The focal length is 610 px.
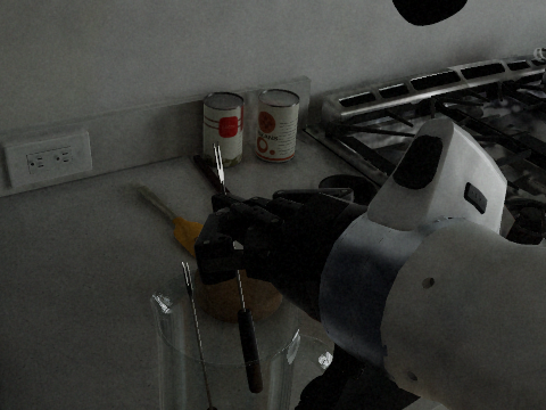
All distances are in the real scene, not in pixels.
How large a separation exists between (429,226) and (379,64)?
104.8 cm

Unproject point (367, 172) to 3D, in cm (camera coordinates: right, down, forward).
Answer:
(16.6, -5.7, 107.5)

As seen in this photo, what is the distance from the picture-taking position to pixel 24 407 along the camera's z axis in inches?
25.11

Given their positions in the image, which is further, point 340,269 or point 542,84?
point 542,84

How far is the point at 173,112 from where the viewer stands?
1043mm

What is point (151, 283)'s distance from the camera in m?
0.81

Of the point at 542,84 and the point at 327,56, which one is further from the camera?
the point at 542,84

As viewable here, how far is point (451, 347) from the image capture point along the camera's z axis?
24.3cm

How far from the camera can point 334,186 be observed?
3.382 feet

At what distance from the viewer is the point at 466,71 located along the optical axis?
1.36 meters

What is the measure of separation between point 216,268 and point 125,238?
21.15 inches

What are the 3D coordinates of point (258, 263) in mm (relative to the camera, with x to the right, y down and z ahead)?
(-9, 35, 372)

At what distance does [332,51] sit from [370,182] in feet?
1.05

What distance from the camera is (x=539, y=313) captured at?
0.22 meters

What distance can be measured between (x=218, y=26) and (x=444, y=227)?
2.729 feet

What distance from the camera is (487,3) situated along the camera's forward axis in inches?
53.71

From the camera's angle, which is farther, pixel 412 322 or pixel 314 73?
pixel 314 73
